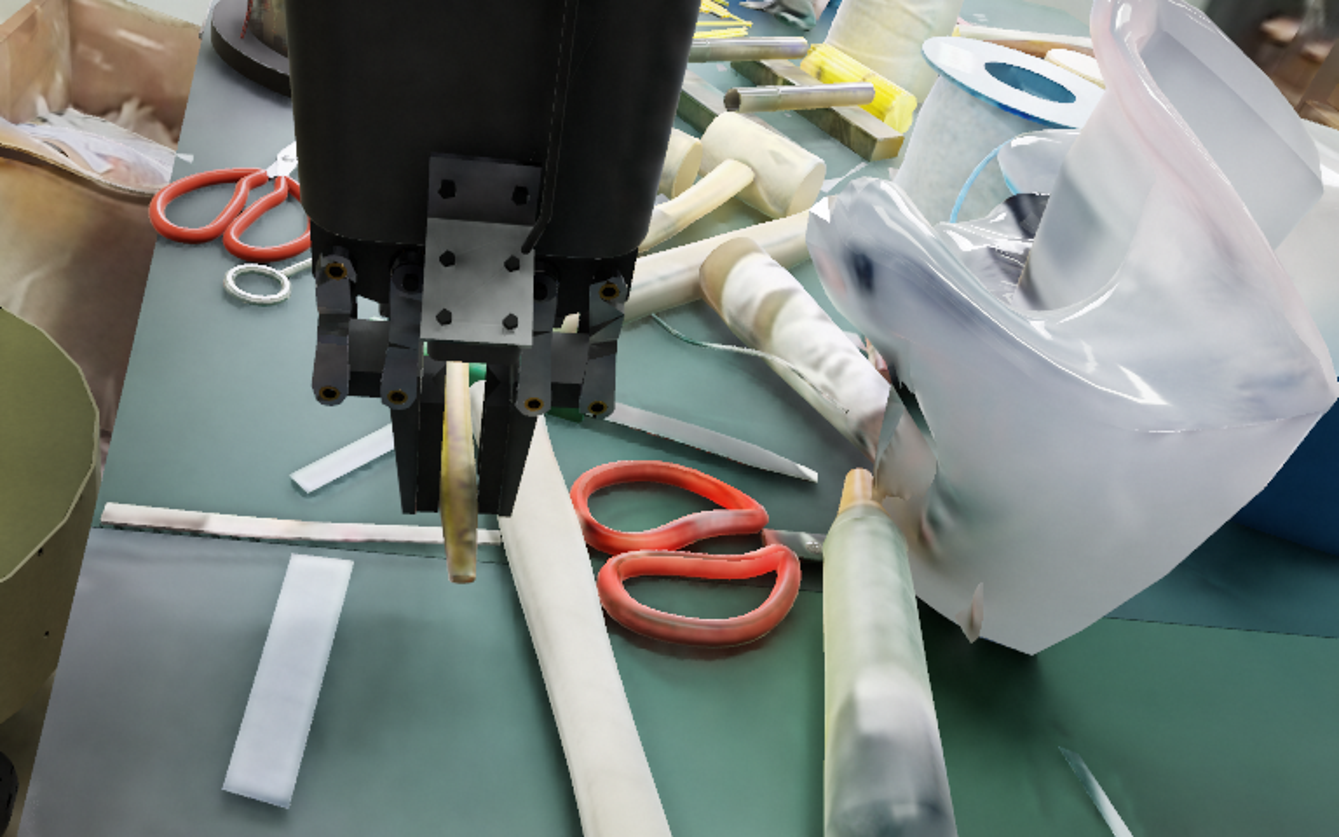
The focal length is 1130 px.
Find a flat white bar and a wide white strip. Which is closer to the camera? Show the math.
Flat white bar: at (555, 551), depth ≈ 45.4 cm
Wide white strip: at (299, 689), depth ≈ 39.5 cm
Compare the depths: 39.5 < 45.4
Closer: wide white strip
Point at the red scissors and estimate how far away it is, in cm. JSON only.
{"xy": [787, 555], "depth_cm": 51.1}
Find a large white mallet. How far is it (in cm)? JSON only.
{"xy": [747, 149], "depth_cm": 80.8}
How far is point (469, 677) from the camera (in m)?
0.423
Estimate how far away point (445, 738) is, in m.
0.398
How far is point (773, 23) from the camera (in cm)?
125.2
